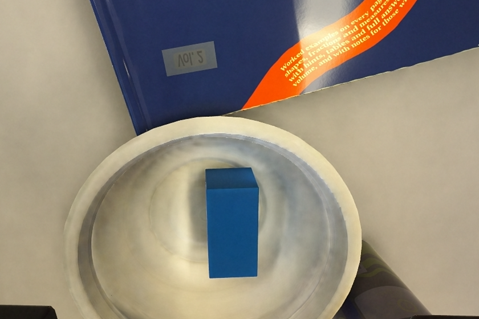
The length of the blue block near (235, 196) is what? Tell me briefly.
Answer: It's about 6.6 centimeters long.
Judging by the image, how wide do you think the blue block near (235, 196) is? Tell me briefly.
Answer: It measures about 3.0 centimeters.
The blue block near (235, 196) is how far from the camera? Tell me briefly.
Answer: Somewhere near 20.2 centimeters.
